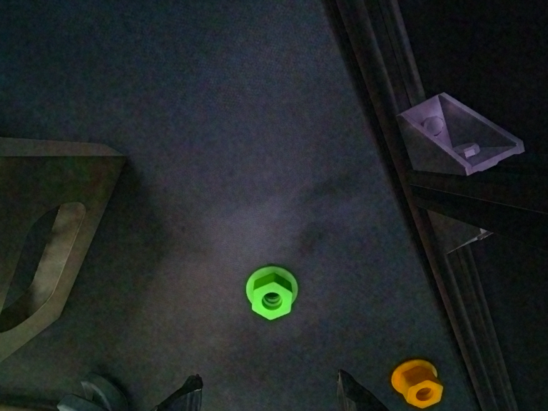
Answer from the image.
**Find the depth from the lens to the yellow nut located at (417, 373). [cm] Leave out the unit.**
14.6

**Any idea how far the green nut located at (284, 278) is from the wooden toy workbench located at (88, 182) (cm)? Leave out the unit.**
11.8

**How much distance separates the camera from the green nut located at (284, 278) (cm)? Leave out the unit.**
13.1

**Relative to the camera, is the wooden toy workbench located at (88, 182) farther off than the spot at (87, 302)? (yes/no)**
No.

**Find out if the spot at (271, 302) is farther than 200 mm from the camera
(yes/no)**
No.

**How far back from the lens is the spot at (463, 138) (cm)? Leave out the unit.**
8.5

